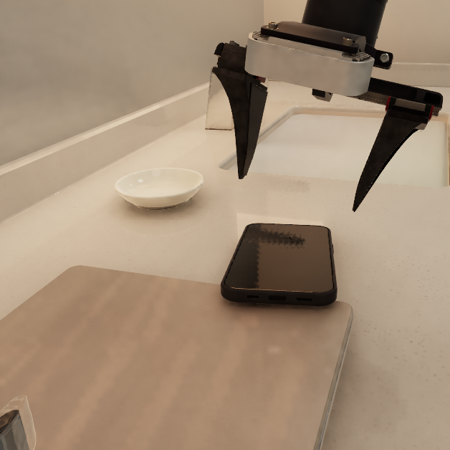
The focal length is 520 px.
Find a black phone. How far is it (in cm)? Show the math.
Pixel: (309, 271)
Endpoints: (230, 262), (334, 266)
Size in pixels = √((334 − 230)² + (266 − 262)²) = 104 px
Actual size ≈ 8.0 cm
Depth = focal length × actual size ÷ size in pixels = 520 × 8.0 ÷ 104 = 40.0 cm
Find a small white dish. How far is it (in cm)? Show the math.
Pixel: (137, 190)
Endpoints: (114, 188), (199, 188)
Size in pixels = 199 − 114 = 85 px
Actual size ≈ 9.3 cm
Depth = focal length × actual size ÷ size in pixels = 520 × 9.3 ÷ 85 = 56.9 cm
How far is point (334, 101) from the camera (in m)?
1.114
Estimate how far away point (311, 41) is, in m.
0.298
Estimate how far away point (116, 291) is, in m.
0.376
